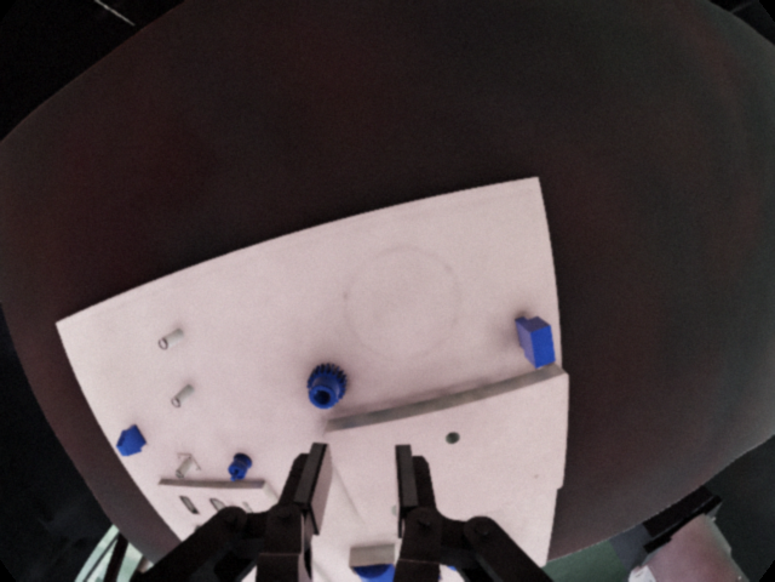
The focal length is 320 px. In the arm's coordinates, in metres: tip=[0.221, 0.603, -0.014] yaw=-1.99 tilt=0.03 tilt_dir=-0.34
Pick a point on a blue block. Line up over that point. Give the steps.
Blue block: at (530, 335)
Spot straight below the gripper: (368, 399)
Gap right in the image ≈ 0.082 m
Gap up in the image ≈ 0.050 m
Image right, in the arm's axes = (cos(yaw), sin(yaw)) = (cos(-1.99), sin(-1.99)) = (-0.407, -0.913)
Image up, in the arm's axes = (-sin(yaw), cos(yaw)) = (0.913, -0.407)
Move = gap right × image right + gap up × image up = 0.082 × (-0.407, -0.913) + 0.050 × (0.913, -0.407) = (0.012, -0.095) m
Target = tip + move = (0.221, 0.603) + (0.012, -0.095) = (0.233, 0.508) m
Length of the move = √(0.012² + (-0.095)²) = 0.096 m
Lined up already (within 0.02 m)? 0.096 ≥ 0.02, so no
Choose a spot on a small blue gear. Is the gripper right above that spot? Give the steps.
Small blue gear: at (323, 382)
Spot straight below the gripper: (368, 399)
Gap right in the image ≈ -0.022 m
Gap up in the image ≈ 0.021 m
Image right, in the arm's axes = (cos(yaw), sin(yaw)) = (cos(-1.99), sin(-1.99)) = (-0.407, -0.913)
Image up, in the arm's axes = (-sin(yaw), cos(yaw)) = (0.913, -0.407)
Move = gap right × image right + gap up × image up = -0.022 × (-0.407, -0.913) + 0.021 × (0.913, -0.407) = (0.028, 0.012) m
Target = tip + move = (0.221, 0.603) + (0.028, 0.012) = (0.249, 0.615) m
Length of the move = √(0.028² + 0.012²) = 0.030 m
Lined up (within 0.02 m)? 0.030 ≥ 0.02, so no
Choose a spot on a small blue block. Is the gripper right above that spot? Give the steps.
Small blue block: at (128, 437)
Spot straight below the gripper: (368, 399)
Gap right in the image ≈ -0.193 m
Gap up in the image ≈ -0.050 m
Image right, in the arm's axes = (cos(yaw), sin(yaw)) = (cos(-1.99), sin(-1.99)) = (-0.407, -0.913)
Image up, in the arm's axes = (-sin(yaw), cos(yaw)) = (0.913, -0.407)
Move = gap right × image right + gap up × image up = -0.193 × (-0.407, -0.913) + (-0.050) × (0.913, -0.407) = (0.033, 0.197) m
Target = tip + move = (0.221, 0.603) + (0.033, 0.197) = (0.254, 0.800) m
Length of the move = √(0.033² + 0.197²) = 0.200 m
Lined up (within 0.02 m)? 0.200 ≥ 0.02, so no
